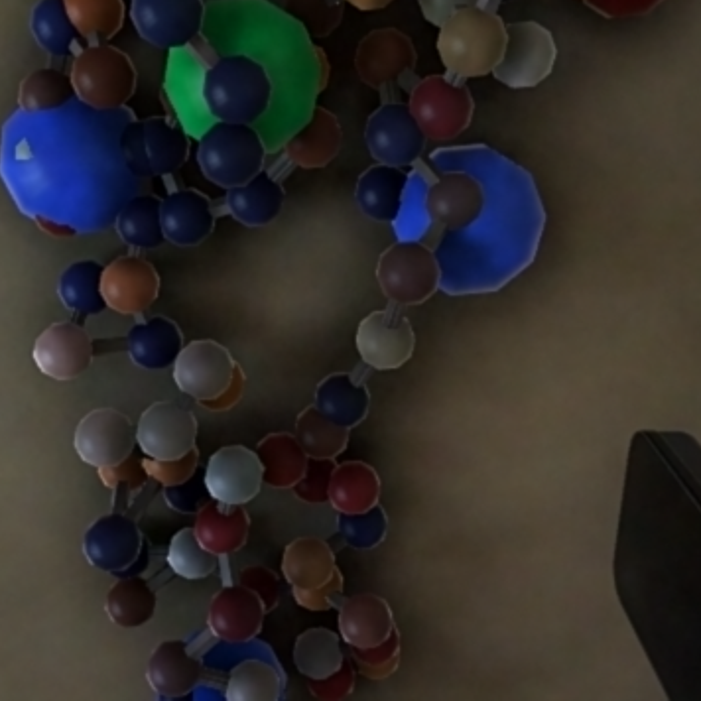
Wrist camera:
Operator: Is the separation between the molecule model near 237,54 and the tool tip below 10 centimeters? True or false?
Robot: true
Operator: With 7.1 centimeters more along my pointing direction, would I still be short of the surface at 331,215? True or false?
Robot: false
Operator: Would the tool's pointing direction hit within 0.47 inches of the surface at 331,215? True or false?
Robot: false
